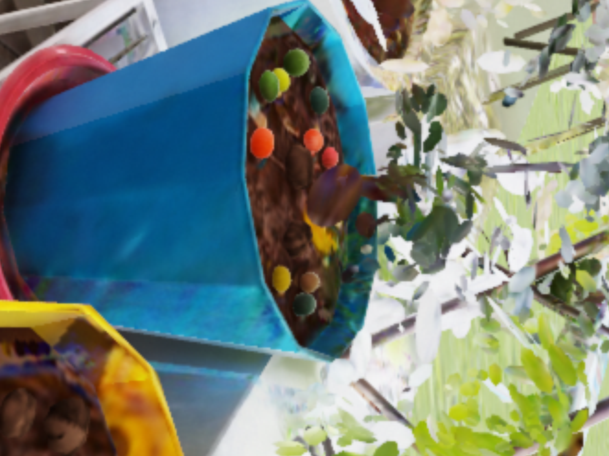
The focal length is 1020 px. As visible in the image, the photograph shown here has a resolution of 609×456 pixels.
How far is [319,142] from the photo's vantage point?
1.974 feet

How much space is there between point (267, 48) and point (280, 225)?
3.83 inches

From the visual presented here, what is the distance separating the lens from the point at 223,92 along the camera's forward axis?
49.8cm

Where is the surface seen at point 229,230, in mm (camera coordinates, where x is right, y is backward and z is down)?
(-37, -493, 1)

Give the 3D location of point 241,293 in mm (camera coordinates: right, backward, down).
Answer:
(-31, -505, 32)

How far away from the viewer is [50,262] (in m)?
0.561

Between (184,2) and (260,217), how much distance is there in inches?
11.21

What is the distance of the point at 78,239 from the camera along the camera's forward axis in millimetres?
545

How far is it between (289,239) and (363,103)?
13.5cm

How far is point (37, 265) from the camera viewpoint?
0.567 meters

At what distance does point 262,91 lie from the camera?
0.549m

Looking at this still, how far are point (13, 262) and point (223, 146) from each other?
16.9 centimetres

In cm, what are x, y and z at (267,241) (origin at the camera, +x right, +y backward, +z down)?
(-2.0, -54.6, 0.7)

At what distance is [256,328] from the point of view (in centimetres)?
52.5

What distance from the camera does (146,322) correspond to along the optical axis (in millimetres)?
564

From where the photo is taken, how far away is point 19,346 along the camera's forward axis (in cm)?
38.7
